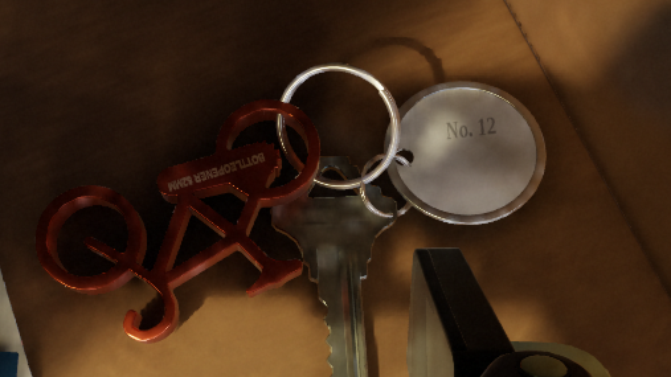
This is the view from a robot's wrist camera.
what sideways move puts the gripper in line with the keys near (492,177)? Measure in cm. 5.6 cm to the right
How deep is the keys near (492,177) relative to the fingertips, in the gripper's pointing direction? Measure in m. 0.026 m
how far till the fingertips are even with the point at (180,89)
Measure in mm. 42 mm
